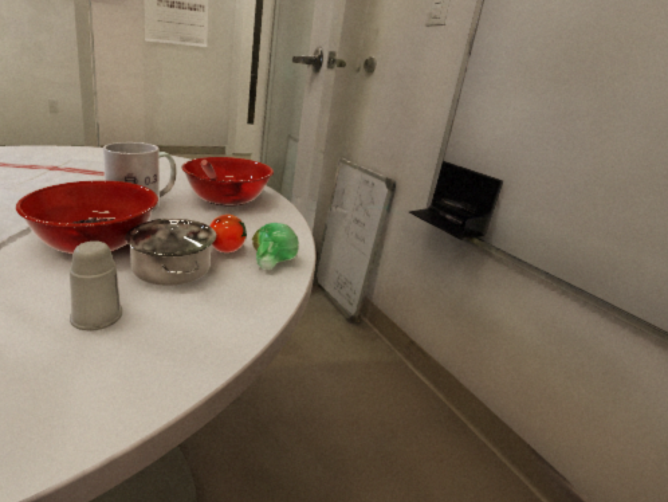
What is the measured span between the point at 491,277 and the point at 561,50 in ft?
1.92

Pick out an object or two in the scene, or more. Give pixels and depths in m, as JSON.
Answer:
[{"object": "red bowl", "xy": [44, 214], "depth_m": 0.426}, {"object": "grey small cylinder", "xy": [85, 275], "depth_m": 0.293}, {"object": "white mug", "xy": [128, 160], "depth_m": 0.492}]

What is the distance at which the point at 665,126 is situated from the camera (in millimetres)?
823

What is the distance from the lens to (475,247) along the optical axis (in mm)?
1212

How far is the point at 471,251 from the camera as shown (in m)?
1.23

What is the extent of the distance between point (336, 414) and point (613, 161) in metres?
0.95

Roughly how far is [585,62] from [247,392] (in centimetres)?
121.8

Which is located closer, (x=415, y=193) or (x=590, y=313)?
(x=590, y=313)

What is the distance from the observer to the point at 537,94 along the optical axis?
98.9cm

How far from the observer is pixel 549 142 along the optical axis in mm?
989

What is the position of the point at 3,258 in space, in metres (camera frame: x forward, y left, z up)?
(0.376, 0.378, -0.010)

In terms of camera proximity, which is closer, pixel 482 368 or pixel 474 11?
pixel 474 11

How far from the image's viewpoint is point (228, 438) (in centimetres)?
108.3

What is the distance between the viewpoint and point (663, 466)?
951mm

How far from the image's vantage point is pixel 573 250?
994mm

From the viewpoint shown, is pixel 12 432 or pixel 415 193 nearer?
pixel 12 432

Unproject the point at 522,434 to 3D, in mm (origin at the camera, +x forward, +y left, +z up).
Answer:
(1193, -463, -463)

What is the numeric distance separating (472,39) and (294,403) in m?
1.17
